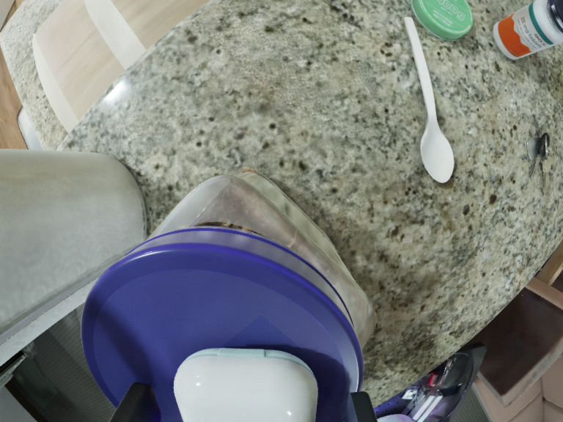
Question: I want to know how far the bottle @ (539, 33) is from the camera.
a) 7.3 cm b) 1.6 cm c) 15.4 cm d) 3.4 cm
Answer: c) 15.4 cm

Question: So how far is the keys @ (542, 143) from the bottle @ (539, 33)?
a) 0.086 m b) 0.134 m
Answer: b) 0.134 m

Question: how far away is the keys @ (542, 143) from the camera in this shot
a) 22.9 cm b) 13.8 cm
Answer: a) 22.9 cm

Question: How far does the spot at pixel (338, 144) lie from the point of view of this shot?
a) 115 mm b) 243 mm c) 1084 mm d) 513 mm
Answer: b) 243 mm

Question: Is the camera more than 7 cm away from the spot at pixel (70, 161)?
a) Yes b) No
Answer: a) Yes

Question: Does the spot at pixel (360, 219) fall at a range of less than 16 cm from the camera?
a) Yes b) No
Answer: b) No

